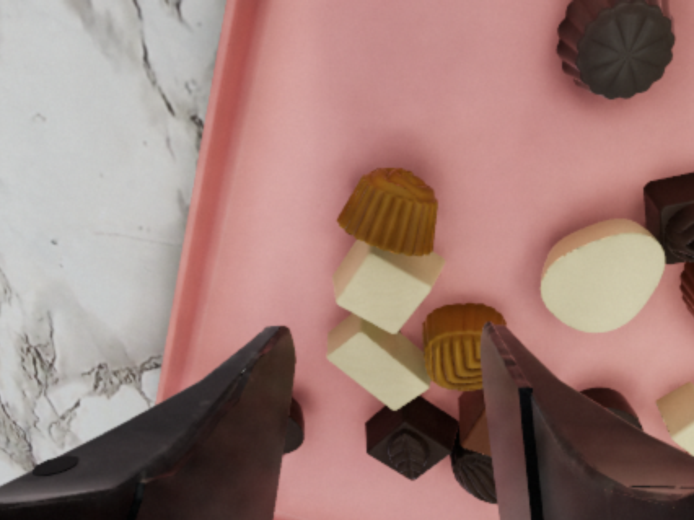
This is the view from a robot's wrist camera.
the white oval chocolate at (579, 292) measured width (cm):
4
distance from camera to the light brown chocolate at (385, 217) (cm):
18
